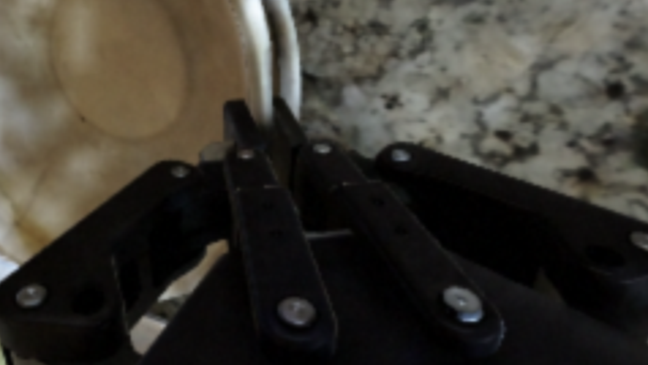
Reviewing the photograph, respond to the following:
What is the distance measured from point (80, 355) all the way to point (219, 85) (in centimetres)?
15.3

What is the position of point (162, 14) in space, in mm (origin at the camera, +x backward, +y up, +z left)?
(-197, 76, 73)

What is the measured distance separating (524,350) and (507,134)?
0.531ft

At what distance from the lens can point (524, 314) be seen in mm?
94

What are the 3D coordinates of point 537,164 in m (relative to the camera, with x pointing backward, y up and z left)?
(-0.240, 0.011, -0.084)

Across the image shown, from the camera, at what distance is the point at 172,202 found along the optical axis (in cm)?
10.8

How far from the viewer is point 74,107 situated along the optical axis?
23.2cm

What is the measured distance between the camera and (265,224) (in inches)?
3.69

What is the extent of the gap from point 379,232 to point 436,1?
5.72 inches

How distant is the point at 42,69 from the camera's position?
226mm

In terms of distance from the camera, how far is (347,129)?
0.25 m

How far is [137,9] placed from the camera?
0.649ft

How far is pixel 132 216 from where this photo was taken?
0.321 feet

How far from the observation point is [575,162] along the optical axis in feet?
0.77

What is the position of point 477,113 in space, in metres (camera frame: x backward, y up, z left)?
(-0.233, 0.032, -0.061)
